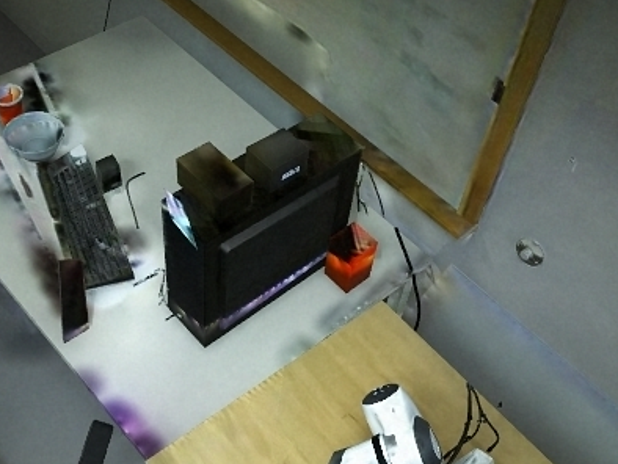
nearest to cam (the dark box at pixel (203,177)|the cube at pixel (356,251)) ... The dark box.
the spot at pixel (545,2) camera range ... 5.0 feet.
the cup at pixel (5,101) distance from the dark box at pixel (203,177) ... 3.1 feet.
farther target (the cup at pixel (5,101), the computer at pixel (270,229)) ... The cup.
the bowl at pixel (43,130) camera range ... 7.5 feet.
far object the spot at pixel (399,22) vs the spot at pixel (606,101) ... The spot at pixel (399,22).
the spot at pixel (322,130) depth ... 6.1 feet.
camera-to-keyboard at pixel (79,192) distance ... 7.1 feet.
